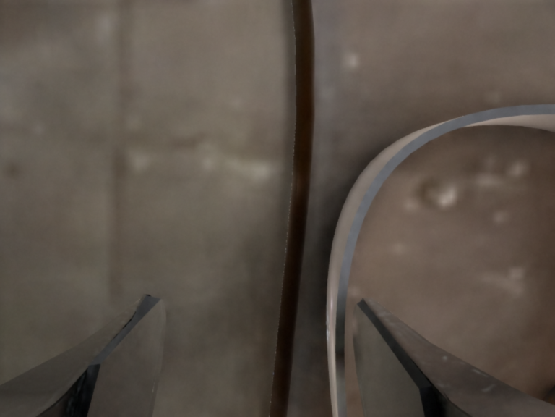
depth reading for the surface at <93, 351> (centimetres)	10.1
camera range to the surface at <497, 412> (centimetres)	7.4
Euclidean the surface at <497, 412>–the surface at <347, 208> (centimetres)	9.9
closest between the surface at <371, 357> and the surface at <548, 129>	surface at <371, 357>
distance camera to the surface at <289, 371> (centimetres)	18.4
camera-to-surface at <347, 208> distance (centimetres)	16.8
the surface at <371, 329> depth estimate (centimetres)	12.2
